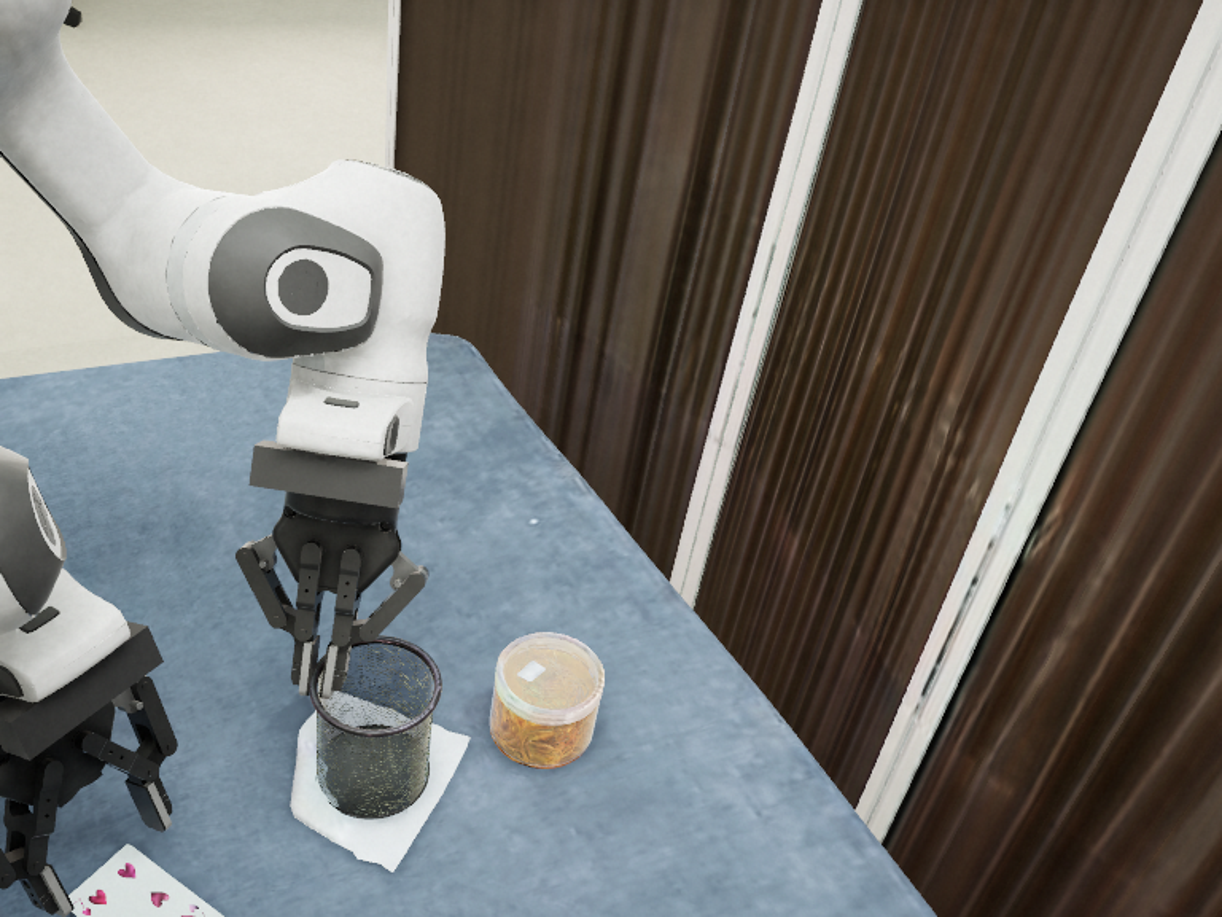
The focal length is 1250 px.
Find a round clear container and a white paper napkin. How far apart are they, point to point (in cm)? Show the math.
Round clear container: pixel (521, 741), depth ≈ 91.8 cm
White paper napkin: pixel (363, 835), depth ≈ 86.4 cm
Difference in the image plane ≈ 11.8 cm
Depth difference = 91.8 - 86.4 = 5.4 cm
Distance = √(difference in the image plane² + depth difference²) = √(11.8² + 5.4²) = 13.0 cm
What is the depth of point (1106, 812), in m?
1.086
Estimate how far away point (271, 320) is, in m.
0.706
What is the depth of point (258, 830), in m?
0.859
